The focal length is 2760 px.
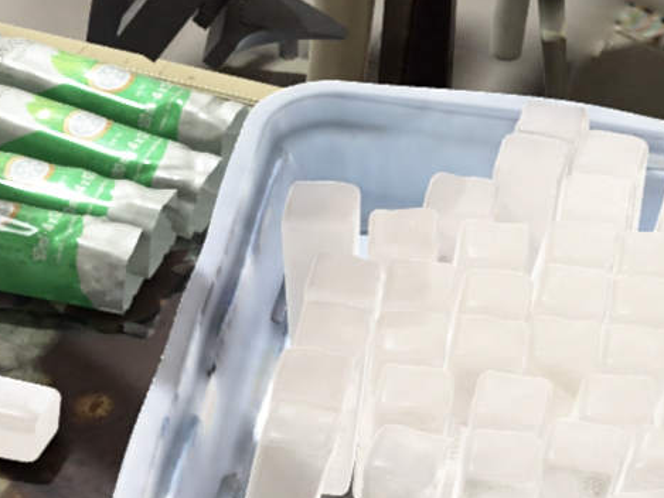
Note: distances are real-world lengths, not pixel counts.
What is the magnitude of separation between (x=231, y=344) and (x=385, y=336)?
0.14 m

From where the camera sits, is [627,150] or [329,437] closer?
[329,437]

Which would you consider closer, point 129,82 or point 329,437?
point 329,437

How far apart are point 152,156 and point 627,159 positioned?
32.3 cm

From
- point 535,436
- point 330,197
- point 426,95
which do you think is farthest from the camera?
point 426,95

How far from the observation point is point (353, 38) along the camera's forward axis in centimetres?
279.1

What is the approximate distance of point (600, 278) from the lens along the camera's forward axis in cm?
156.2

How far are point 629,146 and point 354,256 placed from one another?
0.20m

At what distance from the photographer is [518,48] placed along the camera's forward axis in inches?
139.95

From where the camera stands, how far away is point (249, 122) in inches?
68.45

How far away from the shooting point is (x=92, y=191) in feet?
5.75

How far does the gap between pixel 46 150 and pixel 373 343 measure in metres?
0.36

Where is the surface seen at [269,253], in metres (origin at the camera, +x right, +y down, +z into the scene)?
(-0.039, 0.003, 1.710)

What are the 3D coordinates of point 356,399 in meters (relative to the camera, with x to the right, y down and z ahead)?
(0.014, 0.085, 1.548)

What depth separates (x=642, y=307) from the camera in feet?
5.05

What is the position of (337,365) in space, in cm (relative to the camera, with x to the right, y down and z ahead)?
(0.3, 6.4, 150.6)

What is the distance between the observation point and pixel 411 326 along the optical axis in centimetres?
153.0

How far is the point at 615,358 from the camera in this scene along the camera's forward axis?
1511mm

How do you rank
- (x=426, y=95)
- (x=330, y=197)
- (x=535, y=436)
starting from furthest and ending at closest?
(x=426, y=95) > (x=330, y=197) > (x=535, y=436)

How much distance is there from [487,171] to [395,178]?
60mm

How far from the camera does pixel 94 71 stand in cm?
185.4

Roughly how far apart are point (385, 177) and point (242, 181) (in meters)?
0.13
